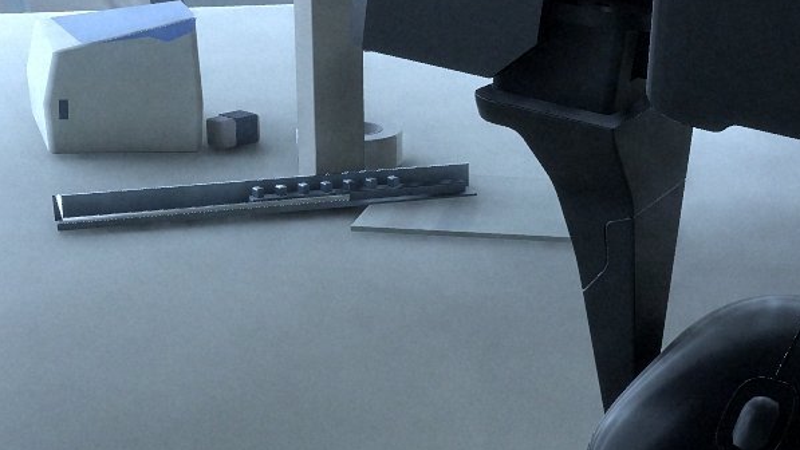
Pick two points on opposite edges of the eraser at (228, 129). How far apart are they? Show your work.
Physical size ≈ 3.2 cm
Opposite edges: (206, 132), (259, 126)
Size in the image = √((259 - 206)² + (132 - 126)²) = 53 px
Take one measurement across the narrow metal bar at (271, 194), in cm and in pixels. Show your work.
Physical size ≈ 21.0 cm
Opposite edges: (53, 213), (468, 178)
Size in the image = √((468 - 53)² + (213 - 178)²) = 416 px
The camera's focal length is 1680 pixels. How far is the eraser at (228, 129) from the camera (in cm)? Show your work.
Depth = focal length × physical size / size in the image = 1680 × 3.2 / 53 = 101.4 cm
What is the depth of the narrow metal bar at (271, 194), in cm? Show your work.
Depth = focal length × physical size / size in the image = 1680 × 21.0 / 416 = 84.8 cm
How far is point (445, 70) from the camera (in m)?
1.19
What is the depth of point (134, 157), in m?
0.94
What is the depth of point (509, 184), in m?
0.90
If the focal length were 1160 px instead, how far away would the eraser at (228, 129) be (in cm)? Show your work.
Depth = focal length × physical size / size in the image = 1160 × 3.2 / 53 = 70.0 cm
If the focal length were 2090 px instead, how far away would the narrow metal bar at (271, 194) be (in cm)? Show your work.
Depth = focal length × physical size / size in the image = 2090 × 21.0 / 416 = 105.5 cm
